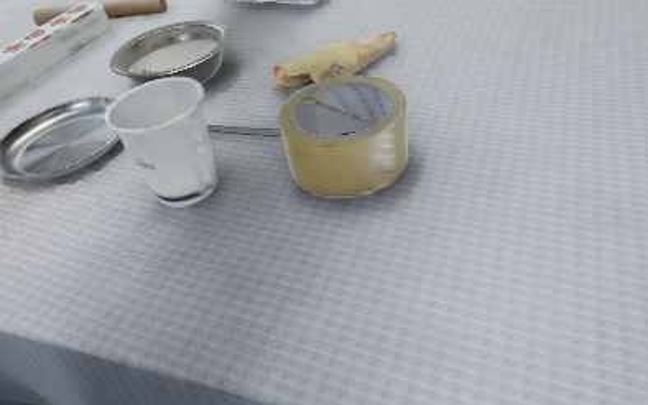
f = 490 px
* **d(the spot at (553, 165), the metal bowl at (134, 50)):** 477 mm
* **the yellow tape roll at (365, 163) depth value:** 357 mm
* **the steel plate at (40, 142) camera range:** 513 mm
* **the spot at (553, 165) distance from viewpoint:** 370 mm
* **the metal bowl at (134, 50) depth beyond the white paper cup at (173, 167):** 210 mm
